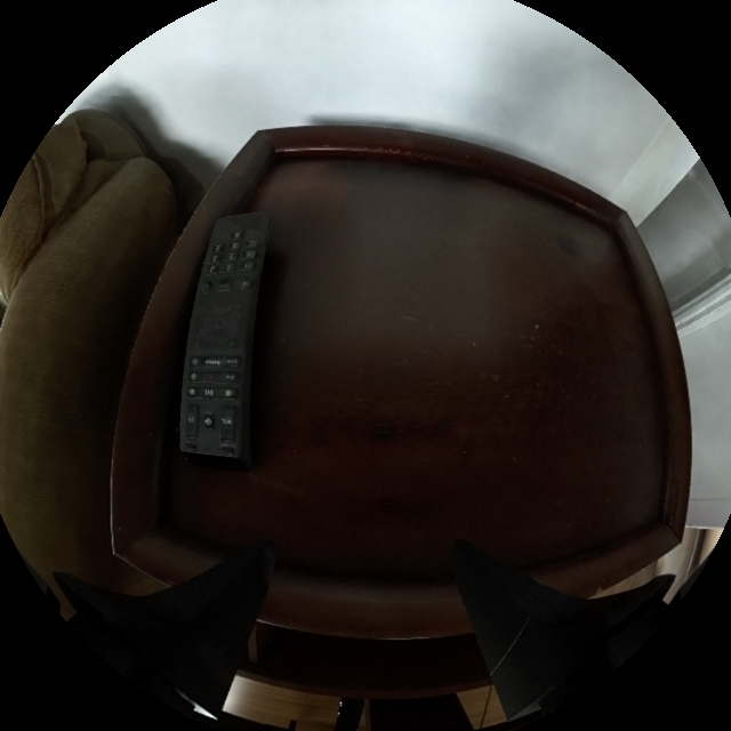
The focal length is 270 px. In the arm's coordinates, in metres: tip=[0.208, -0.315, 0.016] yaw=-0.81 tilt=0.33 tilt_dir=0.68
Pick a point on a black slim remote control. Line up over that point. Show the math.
Black slim remote control: at (207, 356)
Where the gripper would land: (361, 519)
Error right in the picture ≈ -0.092 m
Error up in the picture ≈ 0.092 m
Picture right, in the arm's axes = (cos(yaw), sin(yaw)) = (cos(-0.81), sin(-0.81)) = (0.689, -0.724)
Picture up, in the arm's axes = (-sin(yaw), cos(yaw)) = (0.724, 0.689)
Move = error right × picture right + error up × picture up = -0.092 × (0.689, -0.724) + 0.092 × (0.724, 0.689) = (0.003, 0.130) m
Goal = tip + move = (0.208, -0.315) + (0.003, 0.130) = (0.211, -0.185) m
Distance to move = √(0.003² + 0.130²) = 0.130 m
Lined up to begin with (within 0.02 m)? 0.130 ≥ 0.02, so no
